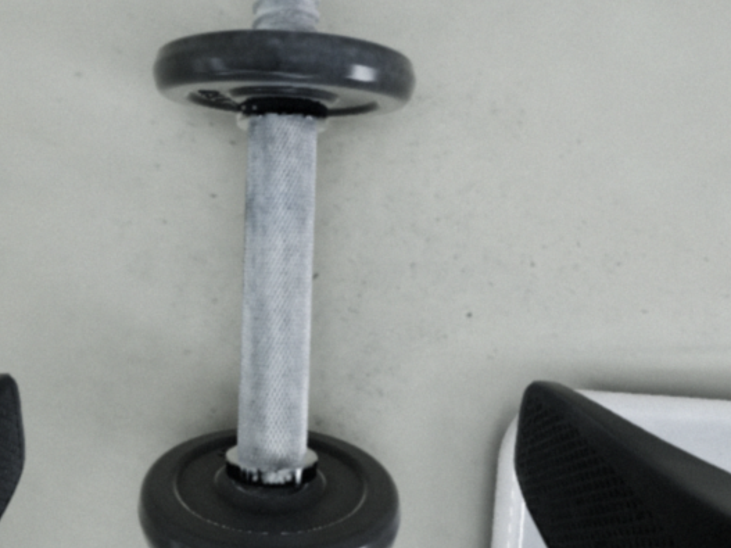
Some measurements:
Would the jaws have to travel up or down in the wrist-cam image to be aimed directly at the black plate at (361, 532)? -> Shift down, then it points at the black plate at (361, 532).
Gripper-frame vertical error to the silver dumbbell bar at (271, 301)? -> The up/down move of the end effector in its own frame that lines it up with the silver dumbbell bar at (271, 301) is 11 mm down.
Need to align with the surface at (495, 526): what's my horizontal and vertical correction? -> Slide 95 mm right and 120 mm down.
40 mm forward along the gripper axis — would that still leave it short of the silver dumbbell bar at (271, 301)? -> Yes
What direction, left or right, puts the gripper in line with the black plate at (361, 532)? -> right
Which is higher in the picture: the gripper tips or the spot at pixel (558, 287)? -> The spot at pixel (558, 287) is higher in the picture.
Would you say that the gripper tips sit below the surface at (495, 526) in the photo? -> No.
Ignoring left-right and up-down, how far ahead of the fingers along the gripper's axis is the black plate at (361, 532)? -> Looks like 46 mm.
